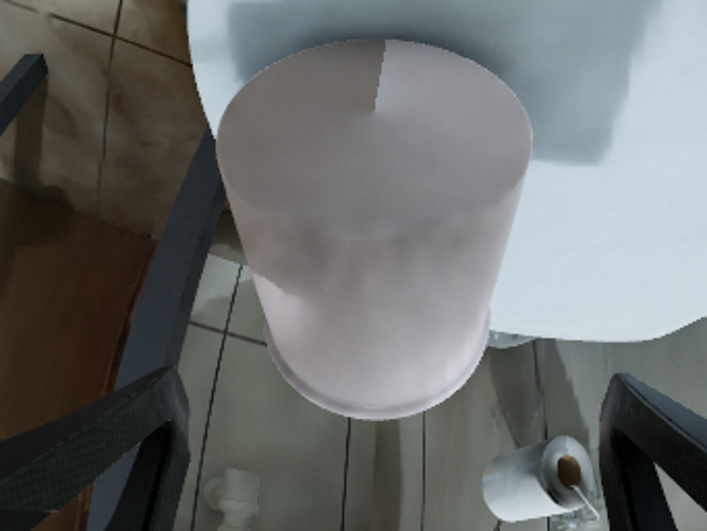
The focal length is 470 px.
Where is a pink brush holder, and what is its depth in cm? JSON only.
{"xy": [330, 179], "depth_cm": 11.3}
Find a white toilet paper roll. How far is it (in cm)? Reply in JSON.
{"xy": [538, 476], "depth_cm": 46.0}
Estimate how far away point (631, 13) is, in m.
0.144
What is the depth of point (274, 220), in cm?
10.7
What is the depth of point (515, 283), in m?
0.295
